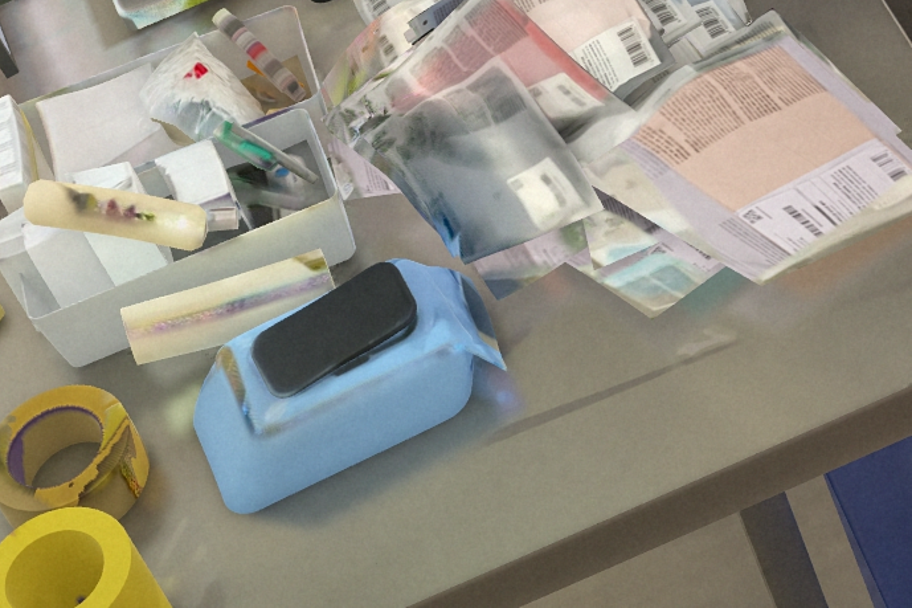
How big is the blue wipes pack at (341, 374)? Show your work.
Actual size ≈ 24.0 cm
Edge pixels: (201, 442), (485, 306)
Apparent size = √((485 - 201)² + (442 - 306)²) = 315 px
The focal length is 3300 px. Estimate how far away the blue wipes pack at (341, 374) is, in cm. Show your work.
Depth = focal length × actual size / apparent size = 3300 × 24.0 / 315 = 251.4 cm
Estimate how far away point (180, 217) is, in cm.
255.1
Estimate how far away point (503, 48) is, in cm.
259.1
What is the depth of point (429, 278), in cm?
249.3
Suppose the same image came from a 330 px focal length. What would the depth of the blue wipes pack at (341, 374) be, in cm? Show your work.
Depth = focal length × actual size / apparent size = 330 × 24.0 / 315 = 25.1 cm
